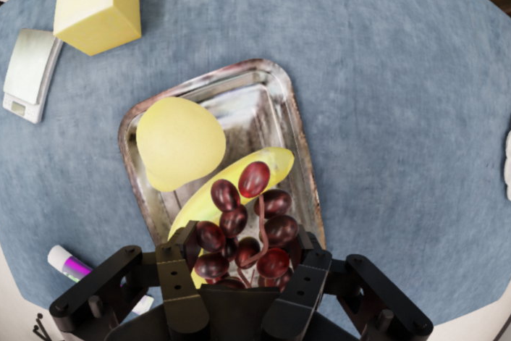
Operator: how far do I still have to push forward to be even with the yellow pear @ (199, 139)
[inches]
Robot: 1.2 inches in the pointing direction.
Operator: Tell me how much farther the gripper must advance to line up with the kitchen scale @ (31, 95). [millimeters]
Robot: Close to 74 millimeters.
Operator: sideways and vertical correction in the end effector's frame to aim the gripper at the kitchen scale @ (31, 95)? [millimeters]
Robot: You'd move 279 millimeters to the left and 137 millimeters up.
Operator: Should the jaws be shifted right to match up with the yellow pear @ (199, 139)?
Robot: nope
